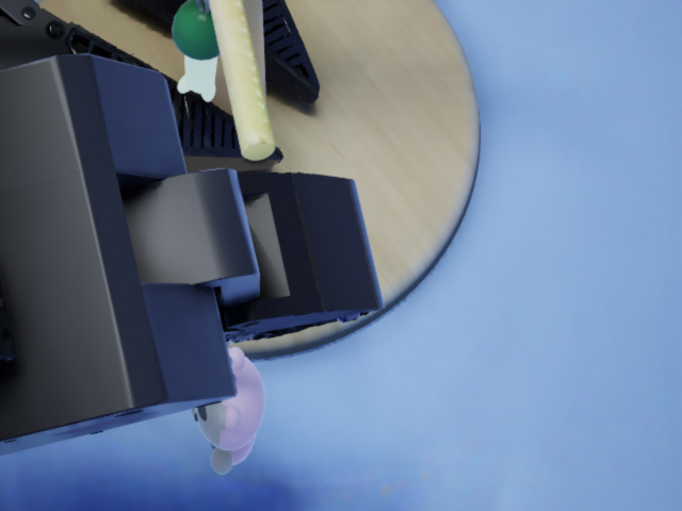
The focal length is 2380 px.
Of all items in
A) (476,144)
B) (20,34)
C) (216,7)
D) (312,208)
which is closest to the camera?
(312,208)

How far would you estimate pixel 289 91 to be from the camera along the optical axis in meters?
0.684

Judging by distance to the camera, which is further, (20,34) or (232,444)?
(20,34)

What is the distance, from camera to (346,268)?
0.452 m

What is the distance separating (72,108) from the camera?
1.150ft

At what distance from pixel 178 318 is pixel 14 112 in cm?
4.0

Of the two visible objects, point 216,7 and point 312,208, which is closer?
point 312,208

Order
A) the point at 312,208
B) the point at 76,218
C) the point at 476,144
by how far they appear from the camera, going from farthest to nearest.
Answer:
the point at 476,144 > the point at 312,208 > the point at 76,218

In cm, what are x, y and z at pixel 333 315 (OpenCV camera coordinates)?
(-0.2, 1.1, 45.1)

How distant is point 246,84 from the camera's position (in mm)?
532

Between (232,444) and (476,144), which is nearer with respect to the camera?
(232,444)

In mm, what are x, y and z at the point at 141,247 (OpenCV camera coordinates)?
(-31, -1, 372)

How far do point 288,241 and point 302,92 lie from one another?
25.2 cm

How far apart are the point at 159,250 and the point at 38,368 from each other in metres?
0.034

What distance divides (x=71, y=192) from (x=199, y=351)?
3.6 centimetres

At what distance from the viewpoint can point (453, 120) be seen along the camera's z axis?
695mm

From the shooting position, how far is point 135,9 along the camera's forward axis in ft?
2.313

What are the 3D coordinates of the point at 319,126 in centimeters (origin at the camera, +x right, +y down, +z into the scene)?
(-0.6, -3.8, 69.3)

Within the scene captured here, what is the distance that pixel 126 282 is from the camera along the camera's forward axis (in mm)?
350

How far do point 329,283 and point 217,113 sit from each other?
0.227m

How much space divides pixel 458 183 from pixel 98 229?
0.347 meters

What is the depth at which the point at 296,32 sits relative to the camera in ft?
2.215

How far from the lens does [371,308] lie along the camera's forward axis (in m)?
0.460
